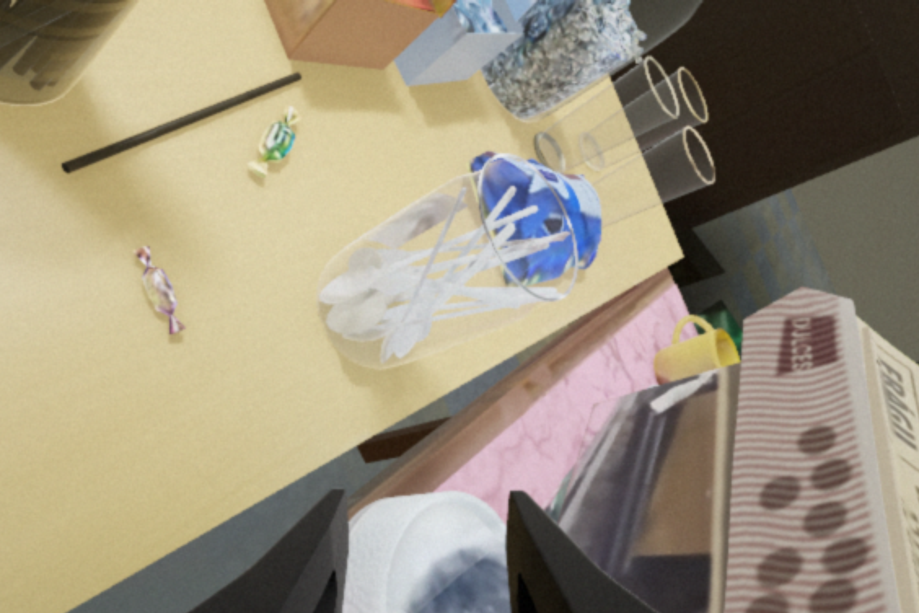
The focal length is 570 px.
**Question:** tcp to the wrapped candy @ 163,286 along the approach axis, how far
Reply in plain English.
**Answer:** Looks like 21.0 cm.

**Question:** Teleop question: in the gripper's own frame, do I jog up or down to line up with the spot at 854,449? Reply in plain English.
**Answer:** Go down.

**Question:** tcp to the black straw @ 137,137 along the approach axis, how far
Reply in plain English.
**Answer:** Looks like 26.3 cm.

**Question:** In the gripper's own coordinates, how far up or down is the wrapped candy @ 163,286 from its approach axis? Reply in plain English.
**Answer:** Move the gripper 3.1 cm down.

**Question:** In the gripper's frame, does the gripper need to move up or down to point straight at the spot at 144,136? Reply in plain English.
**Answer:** Go up.

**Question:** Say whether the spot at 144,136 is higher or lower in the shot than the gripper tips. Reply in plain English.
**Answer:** In the shot, the spot at 144,136 appears higher than the gripper tips.

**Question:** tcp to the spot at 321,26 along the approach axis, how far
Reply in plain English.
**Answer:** Looks like 38.6 cm.

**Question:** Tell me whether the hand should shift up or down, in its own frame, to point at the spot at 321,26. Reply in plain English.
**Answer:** Move up.

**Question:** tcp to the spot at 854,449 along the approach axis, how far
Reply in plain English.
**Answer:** Looks like 17.3 cm.

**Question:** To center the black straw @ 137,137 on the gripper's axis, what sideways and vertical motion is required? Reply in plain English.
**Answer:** Move 17.2 cm left and 4.2 cm up.

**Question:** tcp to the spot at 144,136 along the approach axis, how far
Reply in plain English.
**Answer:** Looks like 26.6 cm.

